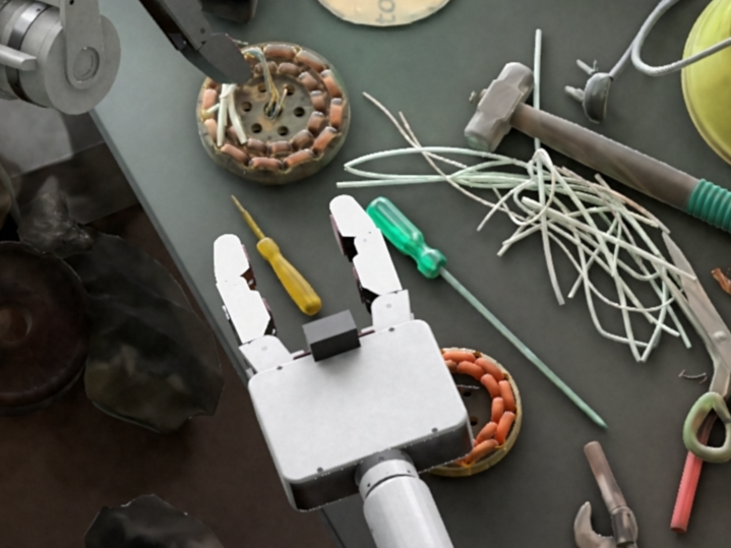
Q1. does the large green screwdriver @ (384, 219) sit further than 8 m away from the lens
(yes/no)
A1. No.

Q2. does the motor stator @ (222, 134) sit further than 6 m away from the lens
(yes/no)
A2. No.

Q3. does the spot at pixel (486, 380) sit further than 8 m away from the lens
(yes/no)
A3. No.

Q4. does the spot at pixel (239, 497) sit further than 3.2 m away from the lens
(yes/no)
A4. Yes.

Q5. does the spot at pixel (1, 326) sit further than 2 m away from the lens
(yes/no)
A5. Yes.

